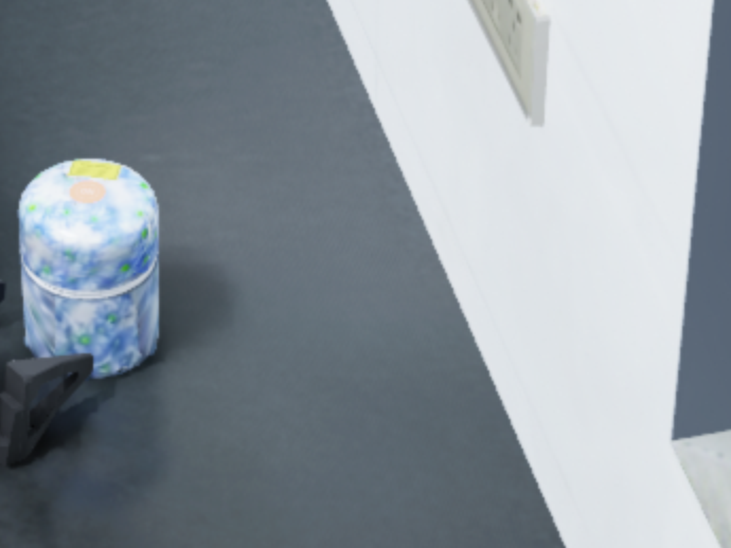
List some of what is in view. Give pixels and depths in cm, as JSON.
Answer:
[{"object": "blue patterned cup", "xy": [77, 329], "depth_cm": 254.3}]

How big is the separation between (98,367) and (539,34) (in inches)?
16.36

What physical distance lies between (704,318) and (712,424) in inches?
3.15

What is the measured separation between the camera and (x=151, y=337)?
2581 millimetres

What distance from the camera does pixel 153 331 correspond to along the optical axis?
8.469ft

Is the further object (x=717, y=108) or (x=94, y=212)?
(x=94, y=212)

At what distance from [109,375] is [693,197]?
59.1 centimetres

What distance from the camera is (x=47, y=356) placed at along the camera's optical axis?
257.0 cm

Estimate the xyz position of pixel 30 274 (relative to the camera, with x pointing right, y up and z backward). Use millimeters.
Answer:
(-212, 0, -2543)

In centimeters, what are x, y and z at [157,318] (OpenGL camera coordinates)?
(-13.4, -2.9, -258.7)

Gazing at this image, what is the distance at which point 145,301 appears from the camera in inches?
100.49

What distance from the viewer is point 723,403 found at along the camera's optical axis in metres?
2.198

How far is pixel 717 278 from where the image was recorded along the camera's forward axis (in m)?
2.136

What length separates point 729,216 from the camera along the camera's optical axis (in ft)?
6.922

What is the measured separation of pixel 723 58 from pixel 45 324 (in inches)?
25.88

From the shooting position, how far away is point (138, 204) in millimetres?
2521
